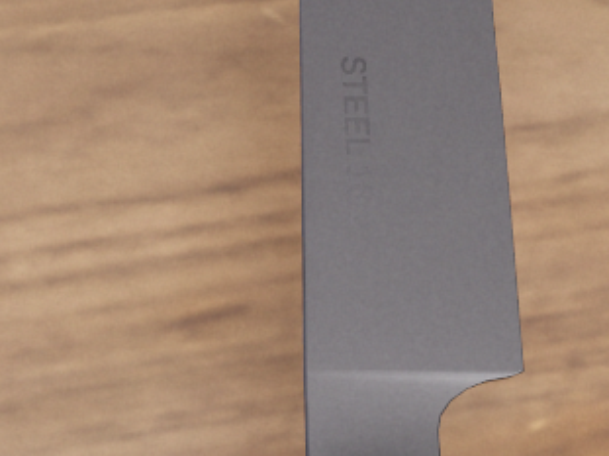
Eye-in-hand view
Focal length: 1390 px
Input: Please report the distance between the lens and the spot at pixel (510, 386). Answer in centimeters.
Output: Maybe 21.7 centimeters.
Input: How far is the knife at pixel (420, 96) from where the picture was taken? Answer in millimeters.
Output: 127 millimeters or so.
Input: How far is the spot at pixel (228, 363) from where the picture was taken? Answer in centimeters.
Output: About 21.3 centimeters.
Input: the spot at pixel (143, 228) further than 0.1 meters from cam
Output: Yes
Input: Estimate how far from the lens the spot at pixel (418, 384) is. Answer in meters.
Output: Estimated at 0.113 meters.
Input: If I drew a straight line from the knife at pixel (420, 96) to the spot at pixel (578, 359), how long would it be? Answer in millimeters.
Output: About 105 millimeters, straight-line.
